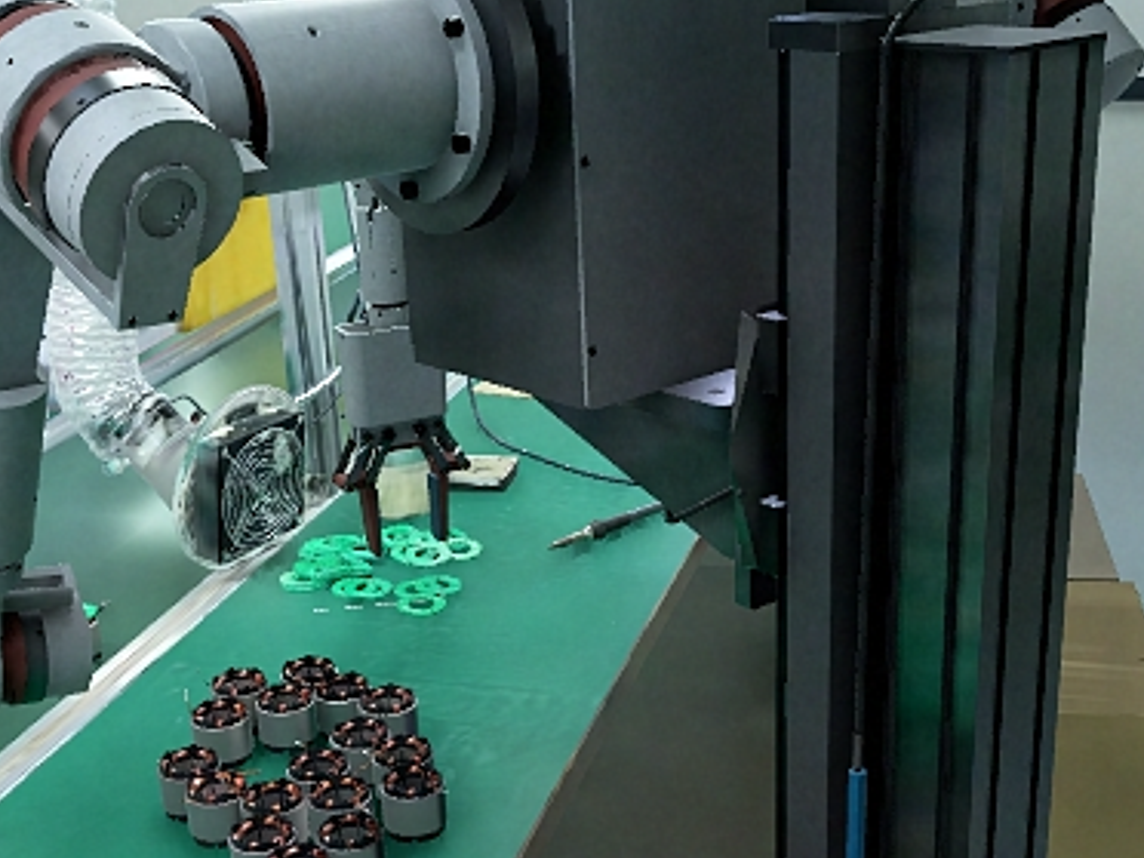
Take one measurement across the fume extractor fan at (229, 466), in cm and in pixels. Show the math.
Real size ≈ 18.0 cm
Opposite edges: (156, 393), (291, 528)
Apparent size = sqrt((291 - 156)^2 + (528 - 393)^2) = 191 px
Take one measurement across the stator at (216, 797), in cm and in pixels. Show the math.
Real size ≈ 5.7 cm
Opposite edges: (199, 845), (227, 768)
Apparent size = sqrt((227 - 199)^2 + (845 - 768)^2) = 82 px
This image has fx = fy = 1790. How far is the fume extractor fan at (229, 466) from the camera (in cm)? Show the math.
Distance = focal length * real size / apparent size = 1790 * 18.0 / 191 = 168.7 cm
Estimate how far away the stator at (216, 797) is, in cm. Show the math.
Distance = focal length * real size / apparent size = 1790 * 5.7 / 82 = 124.4 cm
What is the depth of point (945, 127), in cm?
88.3
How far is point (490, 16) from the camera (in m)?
0.910
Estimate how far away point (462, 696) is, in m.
1.447
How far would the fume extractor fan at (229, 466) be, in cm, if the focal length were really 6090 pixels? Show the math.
Distance = focal length * real size / apparent size = 6090 * 18.0 / 191 = 573.9 cm
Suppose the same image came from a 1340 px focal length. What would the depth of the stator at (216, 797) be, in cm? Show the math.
Distance = focal length * real size / apparent size = 1340 * 5.7 / 82 = 93.1 cm
